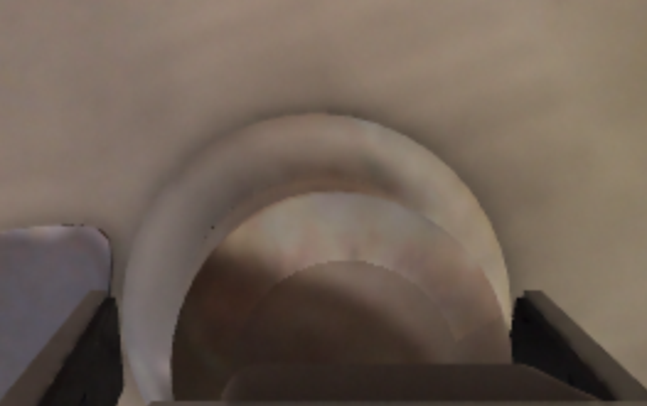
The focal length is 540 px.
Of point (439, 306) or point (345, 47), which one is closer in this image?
point (439, 306)

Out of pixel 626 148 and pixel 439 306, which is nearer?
pixel 439 306

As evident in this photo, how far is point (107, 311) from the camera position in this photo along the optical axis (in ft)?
0.362

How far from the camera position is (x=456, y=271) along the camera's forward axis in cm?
10.2

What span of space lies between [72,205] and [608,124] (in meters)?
0.179

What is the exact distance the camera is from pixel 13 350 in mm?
166

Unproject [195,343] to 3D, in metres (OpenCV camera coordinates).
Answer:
(-0.024, 0.025, 0.098)

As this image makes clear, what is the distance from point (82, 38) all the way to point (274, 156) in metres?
0.078

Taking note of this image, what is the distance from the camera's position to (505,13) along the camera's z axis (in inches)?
7.27

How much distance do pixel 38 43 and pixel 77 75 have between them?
0.056ft

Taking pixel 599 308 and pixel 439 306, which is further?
pixel 599 308

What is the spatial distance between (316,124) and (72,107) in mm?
81

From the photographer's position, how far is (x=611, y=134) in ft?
0.613

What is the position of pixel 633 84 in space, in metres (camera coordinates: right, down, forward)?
(0.102, -0.040, 0.188)

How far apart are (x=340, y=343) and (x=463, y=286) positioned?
2.5cm

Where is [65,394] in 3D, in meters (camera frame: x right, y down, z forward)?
(-0.043, 0.032, 0.088)

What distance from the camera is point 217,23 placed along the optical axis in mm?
176

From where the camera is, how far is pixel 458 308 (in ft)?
0.327

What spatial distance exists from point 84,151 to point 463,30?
13.2cm

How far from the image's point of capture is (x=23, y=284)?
0.546 ft

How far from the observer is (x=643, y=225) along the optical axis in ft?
0.614
